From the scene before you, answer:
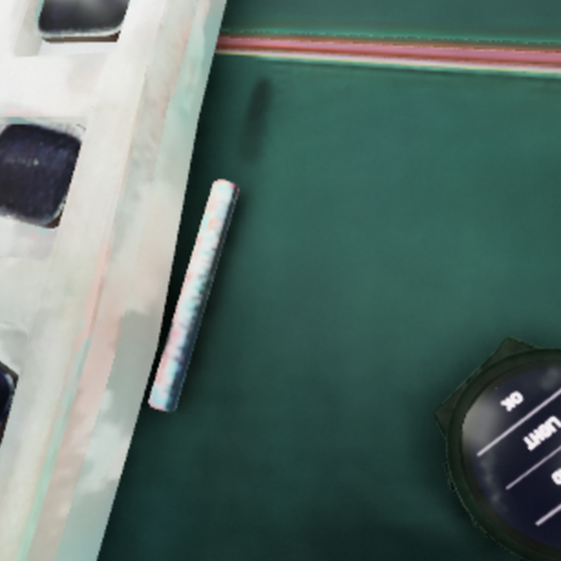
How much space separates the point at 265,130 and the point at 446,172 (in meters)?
0.07

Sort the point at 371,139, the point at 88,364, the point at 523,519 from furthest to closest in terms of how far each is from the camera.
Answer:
the point at 371,139 > the point at 88,364 > the point at 523,519

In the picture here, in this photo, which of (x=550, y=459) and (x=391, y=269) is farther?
(x=391, y=269)

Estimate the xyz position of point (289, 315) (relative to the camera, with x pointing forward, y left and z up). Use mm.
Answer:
(181, -3, -12)

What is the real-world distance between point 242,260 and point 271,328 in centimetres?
2.8

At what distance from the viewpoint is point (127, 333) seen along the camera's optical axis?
173mm

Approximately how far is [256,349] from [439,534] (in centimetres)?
7.8

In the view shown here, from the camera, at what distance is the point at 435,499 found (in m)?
0.15

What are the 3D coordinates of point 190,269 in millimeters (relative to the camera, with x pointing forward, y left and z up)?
(188, 32, 4)

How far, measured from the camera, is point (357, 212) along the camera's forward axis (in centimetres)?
18.1

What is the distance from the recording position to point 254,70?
0.688ft

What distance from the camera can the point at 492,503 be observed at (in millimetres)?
136

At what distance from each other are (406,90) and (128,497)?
171mm

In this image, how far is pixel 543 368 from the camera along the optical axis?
13.9 cm

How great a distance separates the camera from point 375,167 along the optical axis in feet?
0.60

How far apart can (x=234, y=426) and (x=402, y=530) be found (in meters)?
0.06

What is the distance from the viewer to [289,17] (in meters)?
0.21

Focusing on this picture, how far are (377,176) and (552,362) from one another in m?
0.08

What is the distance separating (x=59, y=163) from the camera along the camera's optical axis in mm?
185

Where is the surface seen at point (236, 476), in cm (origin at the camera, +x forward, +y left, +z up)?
(17.4, 1.4, -6.4)

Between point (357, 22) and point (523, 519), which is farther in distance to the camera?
point (357, 22)

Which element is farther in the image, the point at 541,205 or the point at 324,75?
the point at 324,75

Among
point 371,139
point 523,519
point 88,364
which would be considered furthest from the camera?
point 371,139
